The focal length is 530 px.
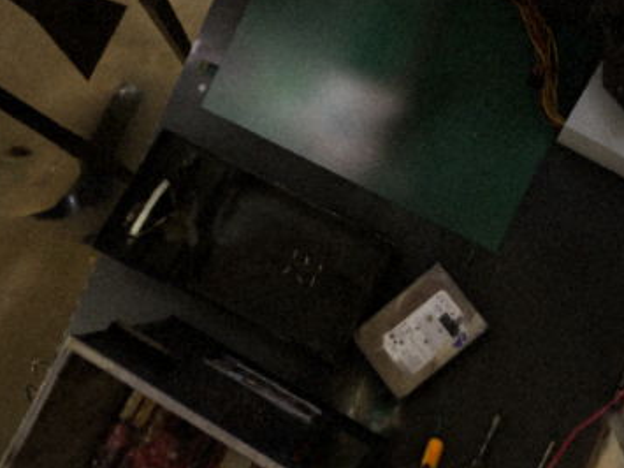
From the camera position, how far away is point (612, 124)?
515 mm

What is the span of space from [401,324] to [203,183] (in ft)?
1.004

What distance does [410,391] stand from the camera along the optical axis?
2.065 feet

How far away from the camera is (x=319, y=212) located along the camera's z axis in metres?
0.696

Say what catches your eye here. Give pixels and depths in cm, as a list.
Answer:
- black tray [195,248]: 72.0 cm
- computer chassis [173,402]: 56.7 cm
- silver hard drive [396,349]: 63.8 cm
- green mat [296,69]: 72.5 cm

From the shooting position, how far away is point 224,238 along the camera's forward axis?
28.97 inches

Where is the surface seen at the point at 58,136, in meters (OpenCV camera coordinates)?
(-0.453, -0.187, 1.128)

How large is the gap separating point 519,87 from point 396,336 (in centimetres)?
34.7

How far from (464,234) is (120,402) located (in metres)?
0.494

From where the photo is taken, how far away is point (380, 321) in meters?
0.646

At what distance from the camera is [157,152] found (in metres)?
0.737

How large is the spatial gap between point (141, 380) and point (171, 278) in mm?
163

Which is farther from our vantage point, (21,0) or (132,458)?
(21,0)

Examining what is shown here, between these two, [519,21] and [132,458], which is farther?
[132,458]

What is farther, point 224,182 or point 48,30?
point 48,30

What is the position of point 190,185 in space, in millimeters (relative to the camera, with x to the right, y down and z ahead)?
(-143, -63, 722)

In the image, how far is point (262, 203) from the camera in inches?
28.40

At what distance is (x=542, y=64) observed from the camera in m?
0.588
